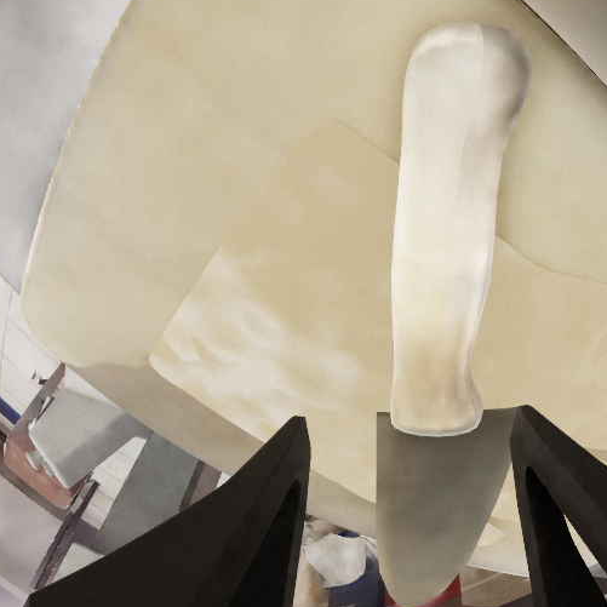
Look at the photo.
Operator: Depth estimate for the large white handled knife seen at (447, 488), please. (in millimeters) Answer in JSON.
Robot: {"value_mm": 179}
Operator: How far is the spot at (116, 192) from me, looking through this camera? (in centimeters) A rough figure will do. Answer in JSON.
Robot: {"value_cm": 14}
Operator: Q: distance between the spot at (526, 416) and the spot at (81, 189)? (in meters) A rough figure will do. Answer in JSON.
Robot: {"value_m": 0.15}
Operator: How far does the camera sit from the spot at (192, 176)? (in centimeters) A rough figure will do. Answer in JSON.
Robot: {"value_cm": 13}
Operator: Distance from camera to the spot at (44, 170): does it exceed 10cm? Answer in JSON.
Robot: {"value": true}
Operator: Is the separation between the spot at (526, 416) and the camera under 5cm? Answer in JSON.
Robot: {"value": false}
